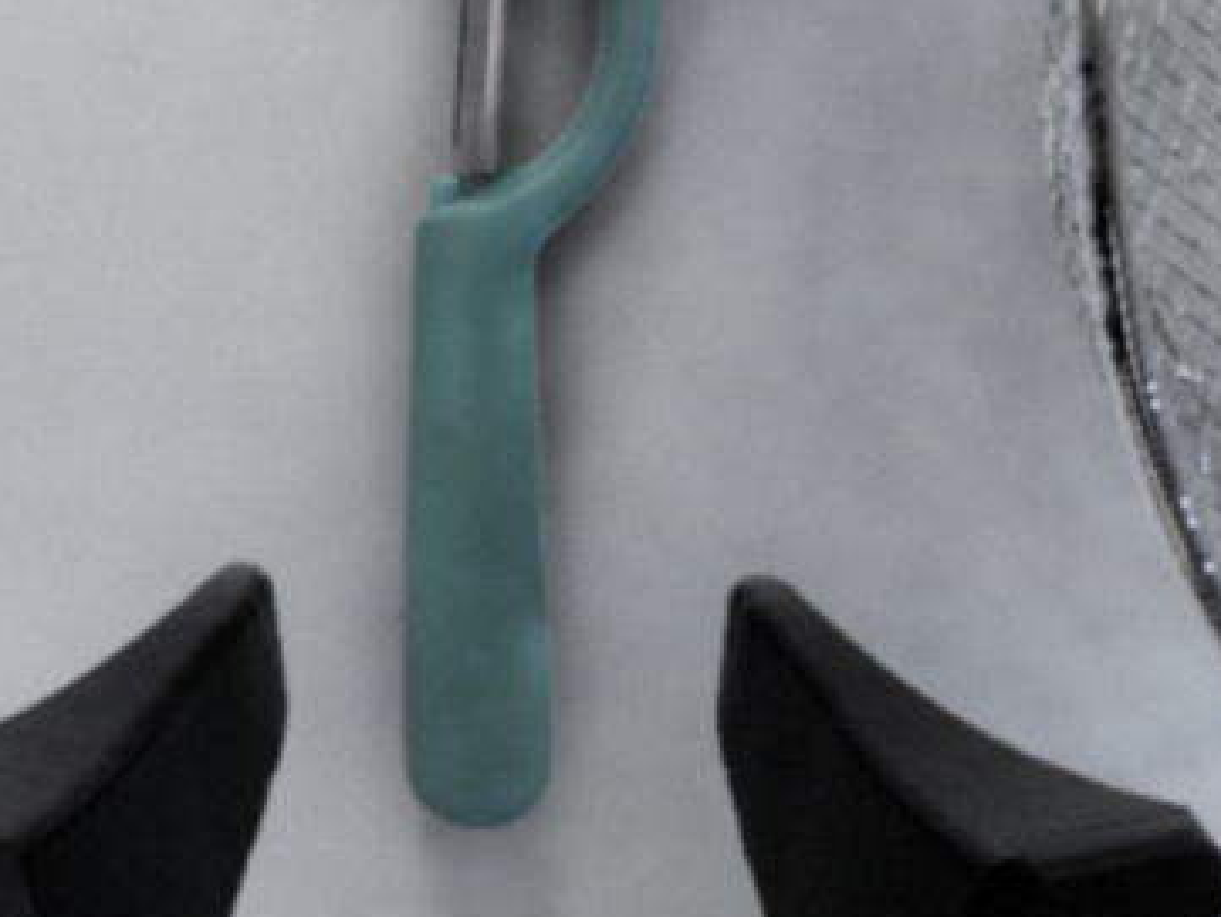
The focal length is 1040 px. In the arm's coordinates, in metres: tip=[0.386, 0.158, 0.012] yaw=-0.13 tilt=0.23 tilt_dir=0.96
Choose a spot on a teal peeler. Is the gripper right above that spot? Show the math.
Teal peeler: pixel (488, 634)
Where the gripper would land: (487, 574)
Gap right in the image ≈ 0.000 m
Gap up in the image ≈ -0.009 m
Image right, in the arm's axes = (cos(yaw), sin(yaw)) = (cos(-0.13), sin(-0.13)) = (0.992, -0.130)
Image up, in the arm's axes = (-sin(yaw), cos(yaw)) = (0.130, 0.992)
Move = gap right × image right + gap up × image up = 0.000 × (0.992, -0.130) + (-0.009) × (0.130, 0.992) = (-0.001, -0.009) m
Goal = tip + move = (0.386, 0.158) + (-0.001, -0.009) = (0.385, 0.149) m
Distance to move = √((-0.001)² + (-0.009)²) = 0.009 m
Lined up (within 0.02 m)? 0.009 < 0.02, so yes
